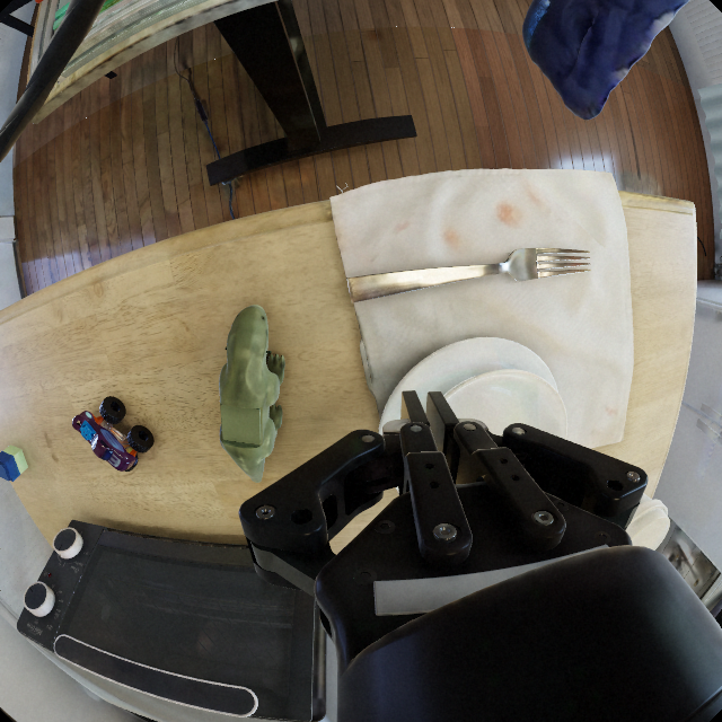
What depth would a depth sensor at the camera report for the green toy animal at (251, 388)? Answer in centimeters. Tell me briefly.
Looks like 22.9 centimeters.

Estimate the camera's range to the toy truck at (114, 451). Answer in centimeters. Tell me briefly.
It's roughly 25.7 centimeters from the lens.

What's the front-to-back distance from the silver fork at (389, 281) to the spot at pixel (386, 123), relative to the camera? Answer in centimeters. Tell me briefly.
It's 62.0 centimeters farther away.

